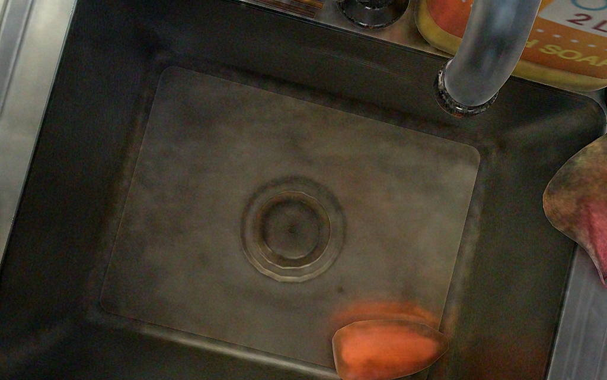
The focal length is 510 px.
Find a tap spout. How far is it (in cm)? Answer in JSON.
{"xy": [507, 34], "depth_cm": 14.3}
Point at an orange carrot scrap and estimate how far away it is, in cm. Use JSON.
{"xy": [405, 354], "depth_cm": 49.5}
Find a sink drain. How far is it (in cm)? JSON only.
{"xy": [281, 235], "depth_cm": 57.5}
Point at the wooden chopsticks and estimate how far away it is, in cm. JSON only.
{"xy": [296, 9], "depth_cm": 36.4}
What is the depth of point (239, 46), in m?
0.464
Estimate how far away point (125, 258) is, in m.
0.535
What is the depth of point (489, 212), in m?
0.532
